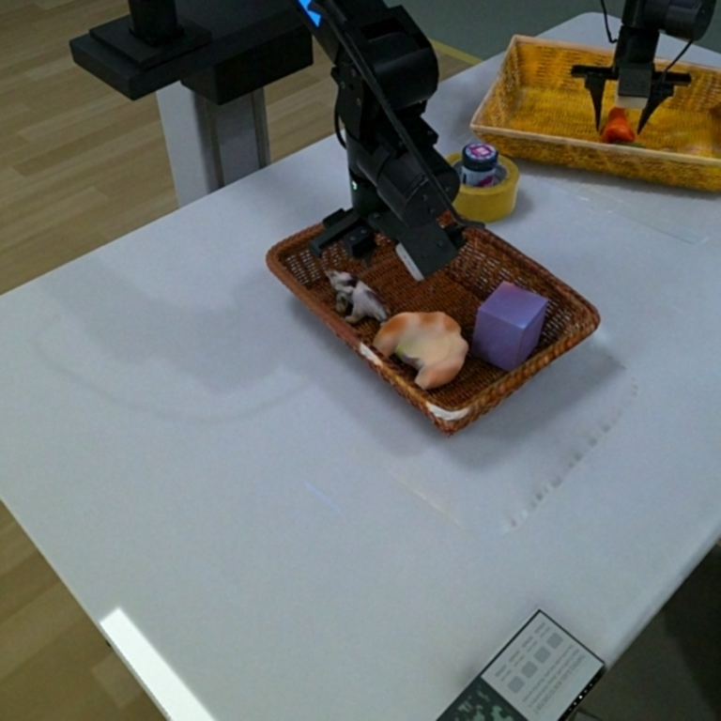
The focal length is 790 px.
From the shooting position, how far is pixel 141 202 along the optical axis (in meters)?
2.43

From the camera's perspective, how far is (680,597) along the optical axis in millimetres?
1007

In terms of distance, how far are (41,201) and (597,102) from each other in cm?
182.9

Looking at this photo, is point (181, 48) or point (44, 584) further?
point (44, 584)

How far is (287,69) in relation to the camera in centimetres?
139.6

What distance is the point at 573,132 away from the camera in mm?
1246

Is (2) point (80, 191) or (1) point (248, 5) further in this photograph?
(2) point (80, 191)

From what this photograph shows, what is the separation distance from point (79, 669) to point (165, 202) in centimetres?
145.5

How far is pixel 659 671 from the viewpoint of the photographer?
3.085ft

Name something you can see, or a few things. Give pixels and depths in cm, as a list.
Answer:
- purple block [494, 338]: 86.9 cm
- croissant [407, 336]: 87.4 cm

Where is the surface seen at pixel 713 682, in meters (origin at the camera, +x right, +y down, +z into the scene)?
(0.415, 0.379, 0.931)

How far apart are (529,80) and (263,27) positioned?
0.47 meters

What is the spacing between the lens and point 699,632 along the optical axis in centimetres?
97.4

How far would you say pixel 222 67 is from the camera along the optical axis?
1294 millimetres

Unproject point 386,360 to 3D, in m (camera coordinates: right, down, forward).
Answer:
(0.027, 0.000, 0.814)

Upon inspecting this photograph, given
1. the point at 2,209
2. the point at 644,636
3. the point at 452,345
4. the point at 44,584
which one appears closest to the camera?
the point at 452,345

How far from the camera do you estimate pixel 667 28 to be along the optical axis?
1.09m

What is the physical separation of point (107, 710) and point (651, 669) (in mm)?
923
